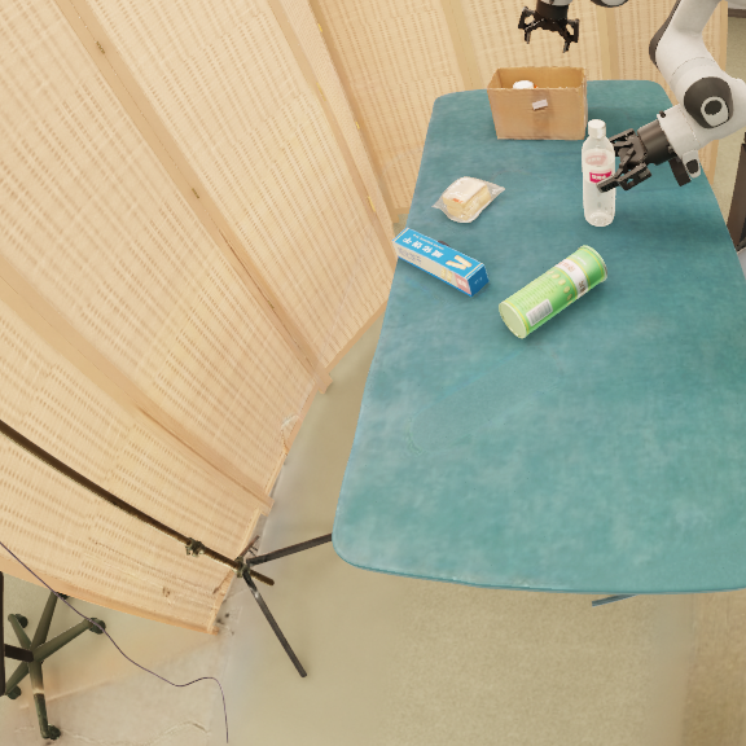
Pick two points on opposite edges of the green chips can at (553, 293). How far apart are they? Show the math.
Physical size ≈ 6.5 cm
Opposite edges: (541, 275), (563, 308)
Size in the image = √((563 − 541)² + (308 − 275)²) = 40 px
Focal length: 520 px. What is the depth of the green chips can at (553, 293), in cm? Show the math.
Distance from the camera = focal length × physical size ÷ size in the image = 520 × 6.5 ÷ 40 = 84.5 cm
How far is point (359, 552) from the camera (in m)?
0.72
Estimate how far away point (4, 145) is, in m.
0.74
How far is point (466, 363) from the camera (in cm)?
85.1
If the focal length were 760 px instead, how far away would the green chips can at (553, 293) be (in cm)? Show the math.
Distance from the camera = focal length × physical size ÷ size in the image = 760 × 6.5 ÷ 40 = 123.5 cm
